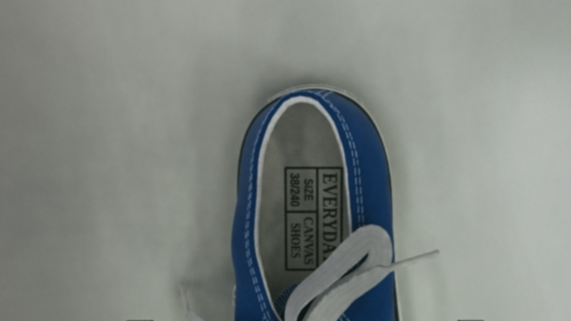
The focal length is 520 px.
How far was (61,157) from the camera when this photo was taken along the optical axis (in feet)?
0.830

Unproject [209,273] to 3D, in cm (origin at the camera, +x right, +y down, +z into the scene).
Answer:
(-3.6, 5.4, 25.2)

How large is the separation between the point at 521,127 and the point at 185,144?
0.157 m

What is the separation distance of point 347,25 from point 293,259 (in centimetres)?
10.9

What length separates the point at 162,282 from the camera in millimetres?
254

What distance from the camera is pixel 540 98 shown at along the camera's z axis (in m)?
0.236

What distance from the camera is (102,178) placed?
252mm

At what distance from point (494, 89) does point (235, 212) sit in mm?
131

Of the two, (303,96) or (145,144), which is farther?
(145,144)

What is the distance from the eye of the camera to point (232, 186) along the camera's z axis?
0.815 feet

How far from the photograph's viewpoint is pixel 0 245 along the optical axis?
10.16 inches

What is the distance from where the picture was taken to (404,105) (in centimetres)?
24.0

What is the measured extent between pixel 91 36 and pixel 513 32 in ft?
0.634

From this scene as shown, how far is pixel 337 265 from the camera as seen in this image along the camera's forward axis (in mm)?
176

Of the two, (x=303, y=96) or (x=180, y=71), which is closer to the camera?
(x=303, y=96)

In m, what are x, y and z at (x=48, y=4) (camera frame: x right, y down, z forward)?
(-0.107, -0.071, 0.248)

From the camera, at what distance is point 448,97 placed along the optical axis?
0.239 metres

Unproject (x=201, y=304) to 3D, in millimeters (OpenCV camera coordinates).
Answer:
(-40, 69, 254)

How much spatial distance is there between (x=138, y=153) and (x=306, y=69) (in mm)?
88

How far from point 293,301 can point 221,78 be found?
11.4cm
